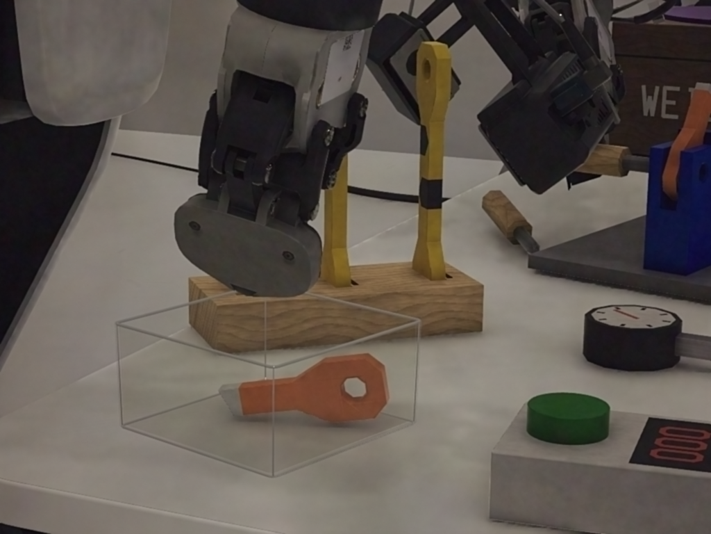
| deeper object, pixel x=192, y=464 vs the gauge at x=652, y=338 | gauge at x=652, y=338 |
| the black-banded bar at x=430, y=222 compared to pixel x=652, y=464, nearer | pixel x=652, y=464 |
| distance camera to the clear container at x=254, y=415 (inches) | 25 |
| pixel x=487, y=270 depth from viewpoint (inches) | 38 |
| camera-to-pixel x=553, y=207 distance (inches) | 45 |
